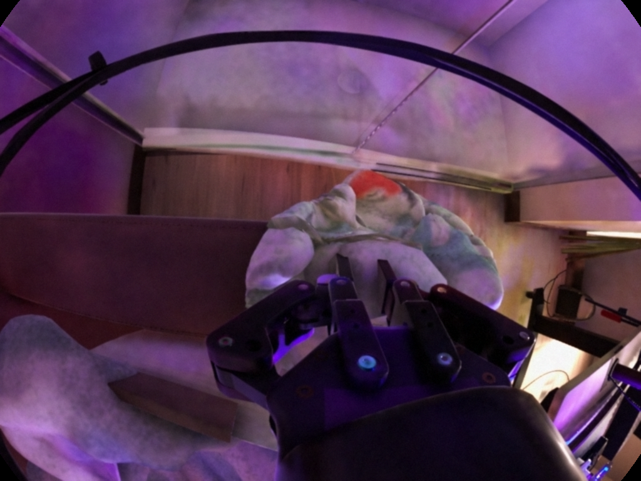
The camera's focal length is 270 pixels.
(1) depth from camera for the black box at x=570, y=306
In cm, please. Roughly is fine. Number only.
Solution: 102
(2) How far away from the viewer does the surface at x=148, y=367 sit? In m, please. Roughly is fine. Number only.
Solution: 0.15
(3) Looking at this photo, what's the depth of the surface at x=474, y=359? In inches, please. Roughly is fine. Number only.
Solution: 3
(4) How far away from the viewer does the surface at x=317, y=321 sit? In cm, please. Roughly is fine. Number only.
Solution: 12
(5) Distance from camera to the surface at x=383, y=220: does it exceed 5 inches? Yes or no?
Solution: yes
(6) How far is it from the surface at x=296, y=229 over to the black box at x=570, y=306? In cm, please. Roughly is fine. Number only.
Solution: 176
